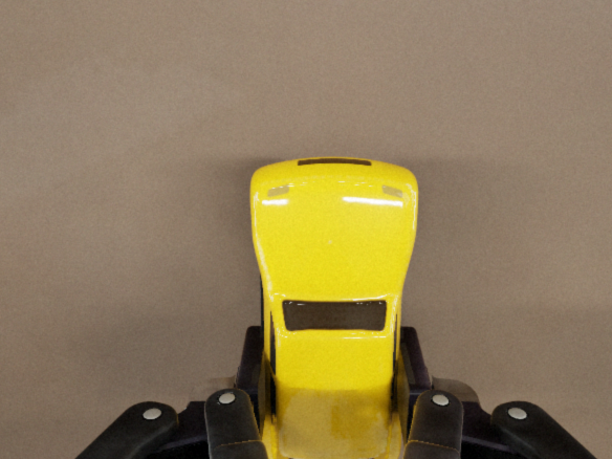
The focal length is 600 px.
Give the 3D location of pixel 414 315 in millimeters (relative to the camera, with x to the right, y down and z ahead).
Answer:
(46, 37, 258)

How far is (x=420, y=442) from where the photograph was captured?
133 millimetres

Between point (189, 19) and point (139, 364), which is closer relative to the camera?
point (189, 19)

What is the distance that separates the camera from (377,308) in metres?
0.167

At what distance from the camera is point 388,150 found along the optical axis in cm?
23.2

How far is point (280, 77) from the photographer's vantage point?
0.729ft

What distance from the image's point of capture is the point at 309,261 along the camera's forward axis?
0.166m

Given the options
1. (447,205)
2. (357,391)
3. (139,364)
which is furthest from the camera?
(139,364)

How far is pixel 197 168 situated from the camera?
0.768 ft

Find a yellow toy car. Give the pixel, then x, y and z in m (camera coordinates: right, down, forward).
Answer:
[359,227], at (0.015, 0.000, 0.164)

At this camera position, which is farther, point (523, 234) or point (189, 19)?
point (523, 234)

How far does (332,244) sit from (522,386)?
0.510ft

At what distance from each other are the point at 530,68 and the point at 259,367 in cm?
14.7

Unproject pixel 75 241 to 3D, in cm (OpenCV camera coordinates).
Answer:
(-9.2, 0.5, 24.4)

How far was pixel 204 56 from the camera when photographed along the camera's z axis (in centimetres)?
21.9

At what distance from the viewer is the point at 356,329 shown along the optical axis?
6.43 inches

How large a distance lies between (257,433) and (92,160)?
136 mm
